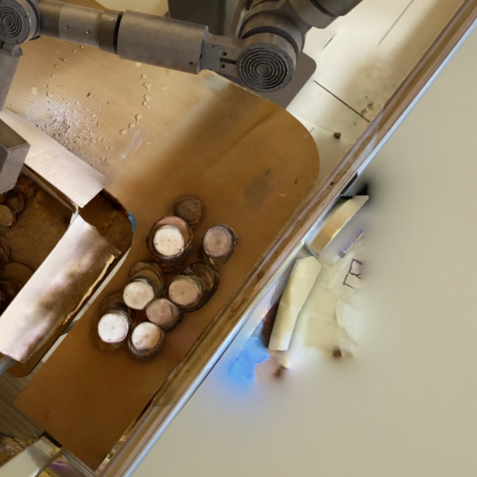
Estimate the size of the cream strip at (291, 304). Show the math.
True size ≈ 13.4 cm
Endpoints: (272, 349), (312, 256)
Size in pixels = sqrt((312 - 272)^2 + (349 - 256)^2) = 101 px
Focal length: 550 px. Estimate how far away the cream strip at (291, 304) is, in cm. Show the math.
Distance from the camera = focal length * true size / size in pixels = 550 * 13.4 / 101 = 73.0 cm
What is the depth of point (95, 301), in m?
0.87
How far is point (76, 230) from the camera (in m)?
0.82
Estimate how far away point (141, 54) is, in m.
0.68
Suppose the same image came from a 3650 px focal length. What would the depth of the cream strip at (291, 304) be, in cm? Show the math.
Distance from the camera = focal length * true size / size in pixels = 3650 * 13.4 / 101 = 484.3 cm
